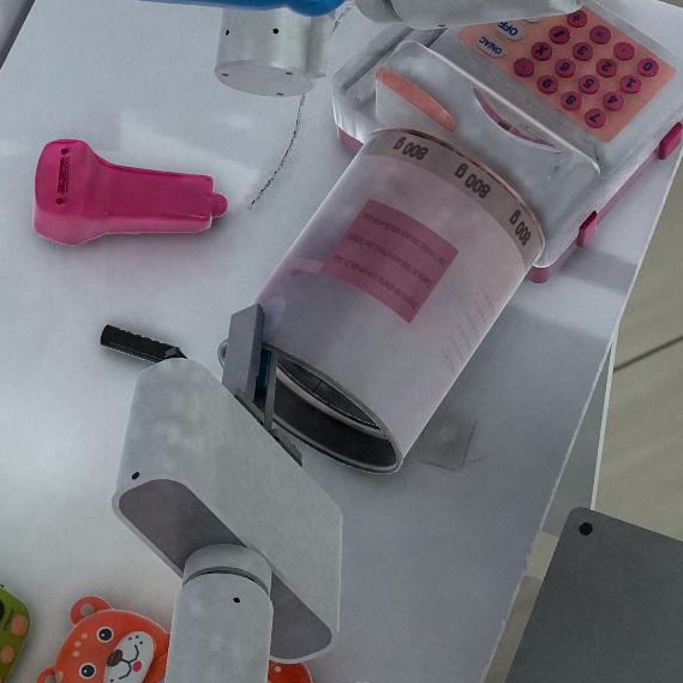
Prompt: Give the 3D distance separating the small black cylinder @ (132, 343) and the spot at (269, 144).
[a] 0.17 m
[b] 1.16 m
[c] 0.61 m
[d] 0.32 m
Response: [a]

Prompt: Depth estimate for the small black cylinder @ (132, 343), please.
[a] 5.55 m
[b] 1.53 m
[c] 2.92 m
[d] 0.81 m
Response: [b]

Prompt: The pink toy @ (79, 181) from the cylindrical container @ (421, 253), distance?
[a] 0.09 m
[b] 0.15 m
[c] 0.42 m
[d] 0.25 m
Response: [d]

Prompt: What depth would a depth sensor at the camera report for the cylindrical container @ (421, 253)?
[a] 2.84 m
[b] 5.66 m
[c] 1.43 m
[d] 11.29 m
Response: [c]

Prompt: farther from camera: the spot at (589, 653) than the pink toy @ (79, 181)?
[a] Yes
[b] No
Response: [a]

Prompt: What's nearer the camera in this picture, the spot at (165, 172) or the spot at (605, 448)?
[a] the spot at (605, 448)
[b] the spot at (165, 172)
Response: [b]

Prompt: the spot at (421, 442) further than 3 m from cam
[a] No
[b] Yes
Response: [a]

